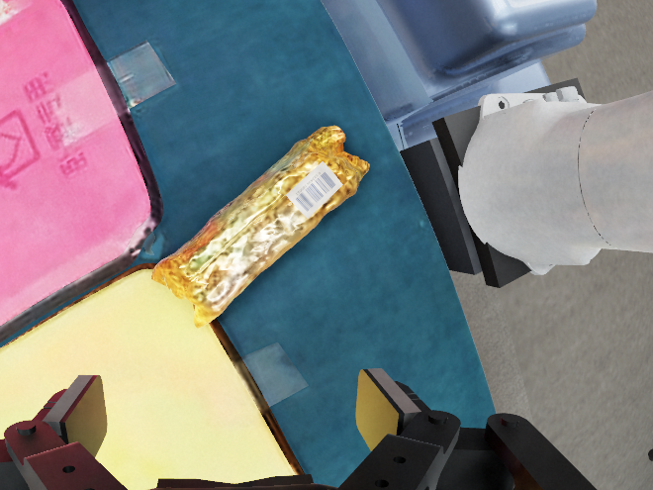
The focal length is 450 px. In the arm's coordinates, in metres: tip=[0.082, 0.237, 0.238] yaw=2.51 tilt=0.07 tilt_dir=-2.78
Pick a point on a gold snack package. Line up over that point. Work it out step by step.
Gold snack package: at (299, 179)
Where the gripper would land: (219, 305)
Error right in the image: about 0.062 m
Error up in the image: about 0.093 m
Image right, in the arm's axes = (cos(yaw), sin(yaw)) = (cos(2.51), sin(2.51)) = (-0.807, 0.590)
Image up, in the arm's axes = (-sin(yaw), cos(yaw)) = (-0.590, -0.807)
Move = error right * image right + error up * image up = 0.062 * (-0.807, 0.590) + 0.093 * (-0.590, -0.807) = (-0.105, -0.038) m
Goal = tip + move = (0.082, 0.237) + (-0.105, -0.038) = (-0.023, 0.199) m
Length of the move = sqrt((-0.105)^2 + (-0.038)^2) = 0.112 m
Lined up to begin with (within 0.02 m)? 0.112 >= 0.02, so no
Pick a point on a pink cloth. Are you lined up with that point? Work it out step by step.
Pink cloth: at (21, 126)
Where the gripper would land: (219, 305)
Error right in the image: about -0.176 m
Error up in the image: about 0.155 m
Image right, in the arm's axes = (cos(yaw), sin(yaw)) = (cos(2.51), sin(2.51)) = (-0.807, 0.590)
Image up, in the arm's axes = (-sin(yaw), cos(yaw)) = (-0.590, -0.807)
Move = error right * image right + error up * image up = -0.176 * (-0.807, 0.590) + 0.155 * (-0.590, -0.807) = (0.051, -0.229) m
Goal = tip + move = (0.082, 0.237) + (0.051, -0.229) = (0.133, 0.008) m
Length of the move = sqrt(0.051^2 + (-0.229)^2) = 0.235 m
Lined up (within 0.02 m)? 0.235 >= 0.02, so no
